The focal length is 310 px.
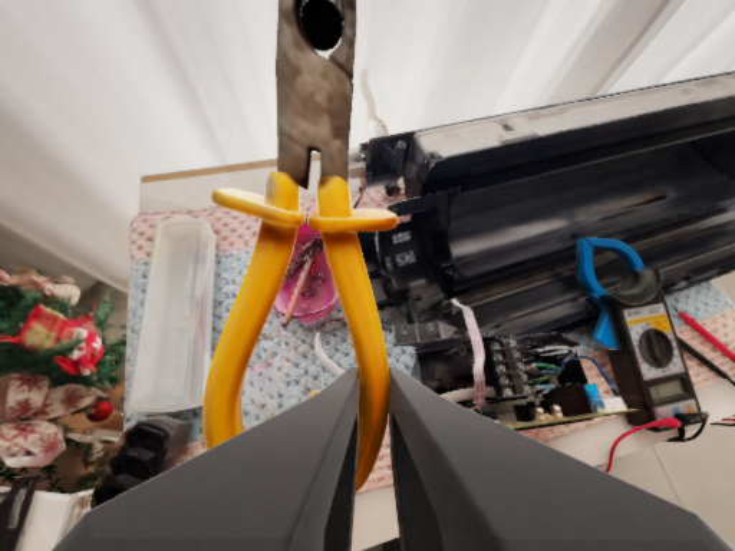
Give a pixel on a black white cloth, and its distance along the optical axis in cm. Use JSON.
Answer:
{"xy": [12, 537], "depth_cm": 31.7}

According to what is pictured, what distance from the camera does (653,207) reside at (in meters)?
0.46

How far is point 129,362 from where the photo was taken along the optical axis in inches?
13.11

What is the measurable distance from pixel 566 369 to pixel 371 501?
0.24 metres

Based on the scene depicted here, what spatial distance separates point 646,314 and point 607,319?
4.1 cm

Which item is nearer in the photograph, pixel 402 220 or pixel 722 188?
pixel 402 220

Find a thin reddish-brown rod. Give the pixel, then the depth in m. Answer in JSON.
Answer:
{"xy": [287, 320], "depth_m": 0.300}

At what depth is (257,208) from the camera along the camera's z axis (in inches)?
2.66

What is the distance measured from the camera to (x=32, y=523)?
0.33m

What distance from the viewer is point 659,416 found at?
32.9cm

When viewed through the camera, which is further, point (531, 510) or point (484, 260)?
point (484, 260)

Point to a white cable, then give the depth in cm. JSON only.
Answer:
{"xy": [320, 353], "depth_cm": 28.3}

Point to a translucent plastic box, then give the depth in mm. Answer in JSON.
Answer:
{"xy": [170, 290], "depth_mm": 327}

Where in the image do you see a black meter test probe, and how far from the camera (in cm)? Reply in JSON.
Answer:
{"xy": [685, 346], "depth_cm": 39.0}

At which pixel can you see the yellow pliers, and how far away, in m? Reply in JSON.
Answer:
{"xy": [326, 82], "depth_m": 0.069}

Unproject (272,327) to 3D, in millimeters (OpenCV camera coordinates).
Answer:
(-112, 61, 361)

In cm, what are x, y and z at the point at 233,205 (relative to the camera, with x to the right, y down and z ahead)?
(-2.9, -1.5, 6.7)

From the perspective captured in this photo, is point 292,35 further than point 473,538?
Yes

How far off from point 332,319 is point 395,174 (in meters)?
0.18

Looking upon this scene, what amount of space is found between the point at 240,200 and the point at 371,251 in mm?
329

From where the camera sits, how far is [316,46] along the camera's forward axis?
7.2 centimetres

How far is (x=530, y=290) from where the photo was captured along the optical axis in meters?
0.40

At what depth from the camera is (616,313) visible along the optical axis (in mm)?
351
